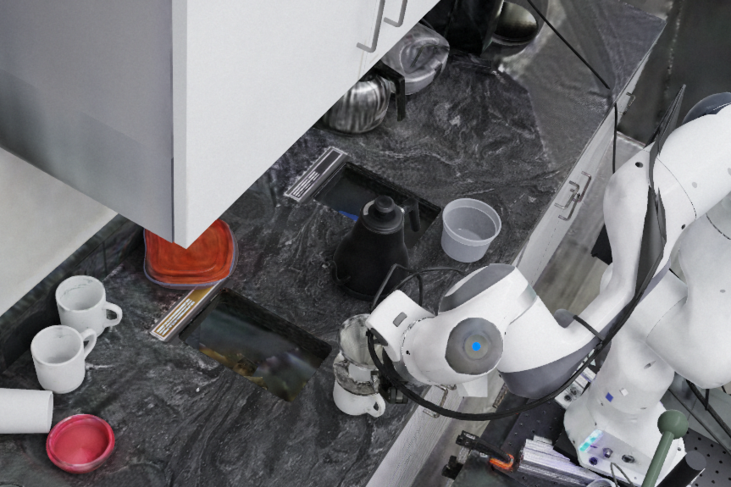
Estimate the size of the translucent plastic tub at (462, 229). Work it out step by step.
Actual size ~ 12.8 cm
Opposite edges: (470, 262), (472, 199)
Apparent size = sqrt((472 - 470)**2 + (262 - 199)**2) = 63 px
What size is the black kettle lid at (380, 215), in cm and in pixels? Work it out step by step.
Actual size ~ 6.5 cm
Opposite edges: (367, 227), (395, 204)
Apparent size = sqrt((395 - 367)**2 + (227 - 204)**2) = 36 px
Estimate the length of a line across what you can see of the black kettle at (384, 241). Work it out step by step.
Actual size ~ 22.0 cm
Opposite edges: (346, 293), (416, 199)
Apparent size = sqrt((416 - 346)**2 + (293 - 199)**2) = 117 px
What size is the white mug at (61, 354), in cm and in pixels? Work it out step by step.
Actual size ~ 11.3 cm
Opposite edges: (57, 393), (65, 326)
Apparent size = sqrt((65 - 57)**2 + (393 - 326)**2) = 67 px
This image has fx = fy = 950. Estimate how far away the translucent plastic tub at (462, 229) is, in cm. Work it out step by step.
Distance = focal length * actual size / apparent size = 950 * 12.8 / 63 = 193.0 cm
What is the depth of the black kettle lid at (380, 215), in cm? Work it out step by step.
Distance = focal length * actual size / apparent size = 950 * 6.5 / 36 = 171.5 cm
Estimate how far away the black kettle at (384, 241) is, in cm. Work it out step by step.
Distance = focal length * actual size / apparent size = 950 * 22.0 / 117 = 178.6 cm
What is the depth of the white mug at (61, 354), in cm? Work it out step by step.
Distance = focal length * actual size / apparent size = 950 * 11.3 / 67 = 160.2 cm
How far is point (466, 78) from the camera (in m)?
2.286
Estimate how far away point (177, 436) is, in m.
1.545
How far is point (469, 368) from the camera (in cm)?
110.6
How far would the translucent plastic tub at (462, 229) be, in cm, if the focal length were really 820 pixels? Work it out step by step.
Distance = focal length * actual size / apparent size = 820 * 12.8 / 63 = 166.6 cm
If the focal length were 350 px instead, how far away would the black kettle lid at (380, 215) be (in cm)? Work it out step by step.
Distance = focal length * actual size / apparent size = 350 * 6.5 / 36 = 63.2 cm
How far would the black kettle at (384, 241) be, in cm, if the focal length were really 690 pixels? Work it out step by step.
Distance = focal length * actual size / apparent size = 690 * 22.0 / 117 = 129.7 cm
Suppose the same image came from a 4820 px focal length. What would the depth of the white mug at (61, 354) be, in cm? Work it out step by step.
Distance = focal length * actual size / apparent size = 4820 * 11.3 / 67 = 812.9 cm
